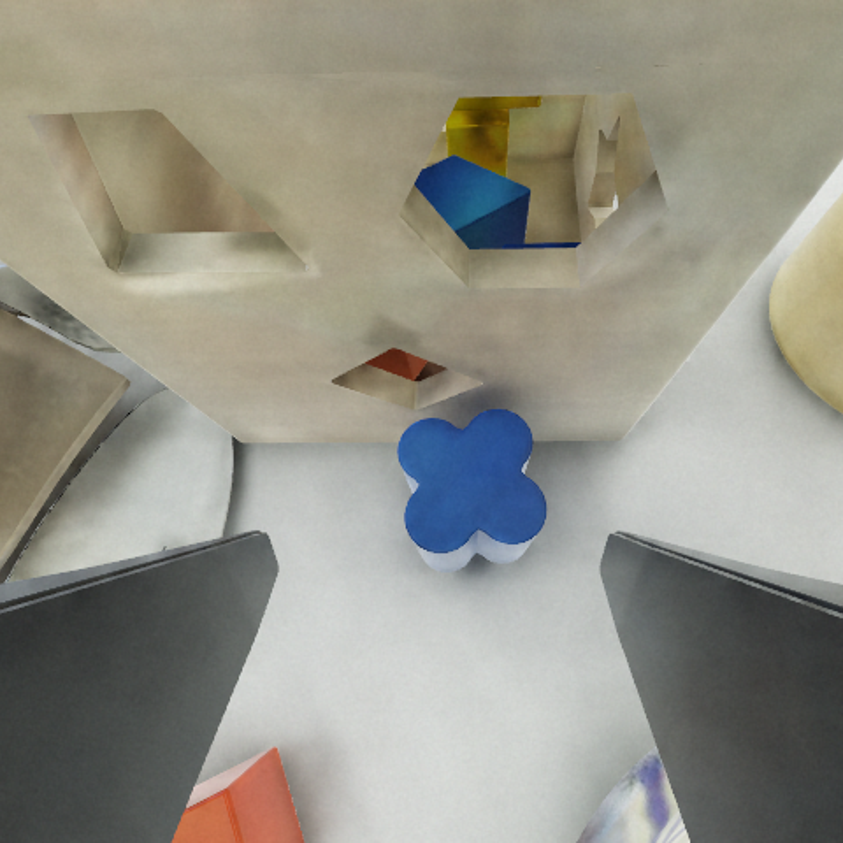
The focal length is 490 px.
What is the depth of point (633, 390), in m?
0.132
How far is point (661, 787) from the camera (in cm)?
9.9
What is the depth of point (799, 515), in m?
0.157
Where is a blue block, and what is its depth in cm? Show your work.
Location: (483, 485)
Endpoints: (409, 499), (533, 482)
Size in pixels = sqrt((533 - 409)^2 + (499 - 482)^2) = 125 px
Physical size: about 3.2 cm
Depth = focal length * physical size / size in pixels = 490 * 3.2 / 125 = 12.5 cm
